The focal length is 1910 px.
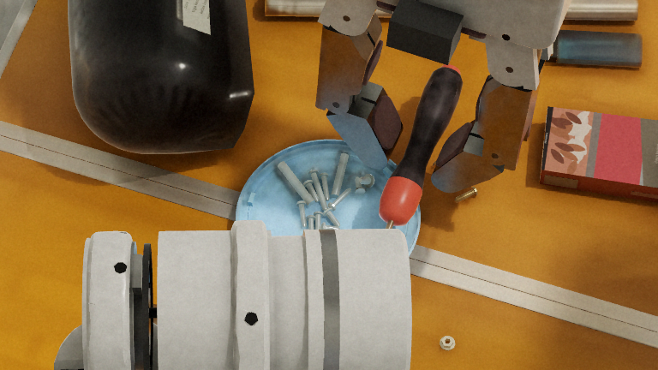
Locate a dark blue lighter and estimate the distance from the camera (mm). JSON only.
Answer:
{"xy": [584, 44], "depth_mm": 1362}

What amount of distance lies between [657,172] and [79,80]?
1.305ft

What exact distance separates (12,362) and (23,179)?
13.8 cm

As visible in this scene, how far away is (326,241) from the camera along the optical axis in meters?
0.75

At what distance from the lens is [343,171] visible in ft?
4.35

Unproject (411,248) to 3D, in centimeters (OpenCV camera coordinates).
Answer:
(5.6, 4.3, 129.2)

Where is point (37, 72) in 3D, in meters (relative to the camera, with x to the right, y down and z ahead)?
(-0.211, -0.081, 1.381)

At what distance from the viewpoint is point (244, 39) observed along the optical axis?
1310 mm

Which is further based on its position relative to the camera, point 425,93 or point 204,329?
point 425,93

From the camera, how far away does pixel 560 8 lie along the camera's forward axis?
1125 millimetres

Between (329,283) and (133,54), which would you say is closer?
(329,283)

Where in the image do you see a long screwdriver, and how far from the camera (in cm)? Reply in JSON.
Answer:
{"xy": [431, 122], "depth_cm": 129.5}

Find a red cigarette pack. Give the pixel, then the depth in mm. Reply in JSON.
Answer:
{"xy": [631, 141], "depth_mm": 1315}

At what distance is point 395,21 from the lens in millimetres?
1149

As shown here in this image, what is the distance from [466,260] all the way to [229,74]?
205 millimetres

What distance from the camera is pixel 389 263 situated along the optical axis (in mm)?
745

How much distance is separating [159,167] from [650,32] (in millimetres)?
367

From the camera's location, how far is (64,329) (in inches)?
50.75

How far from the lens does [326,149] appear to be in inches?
52.78

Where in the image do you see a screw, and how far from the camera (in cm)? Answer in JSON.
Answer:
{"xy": [314, 179], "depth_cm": 132.4}
